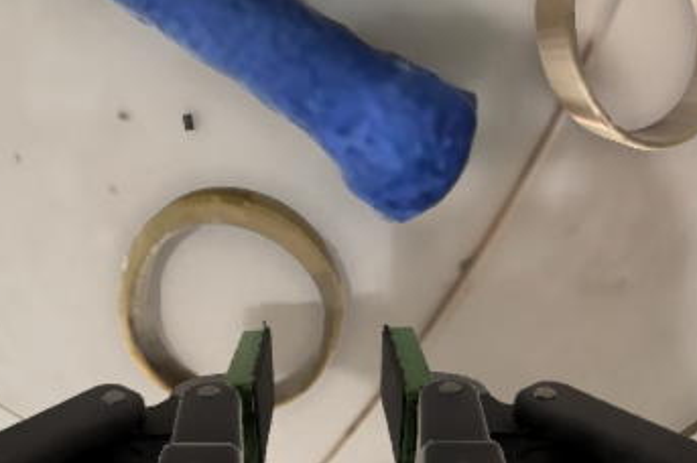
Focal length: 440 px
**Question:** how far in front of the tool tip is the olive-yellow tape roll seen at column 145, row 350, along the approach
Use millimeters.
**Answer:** about 26 mm

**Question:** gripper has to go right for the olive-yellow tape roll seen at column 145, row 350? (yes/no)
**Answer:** no

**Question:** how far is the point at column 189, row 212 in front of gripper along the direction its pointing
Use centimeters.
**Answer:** about 1.4 cm

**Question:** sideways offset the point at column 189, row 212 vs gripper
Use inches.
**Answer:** left: 1.7 in

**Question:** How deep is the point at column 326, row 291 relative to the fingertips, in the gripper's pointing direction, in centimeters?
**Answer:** about 2.0 cm

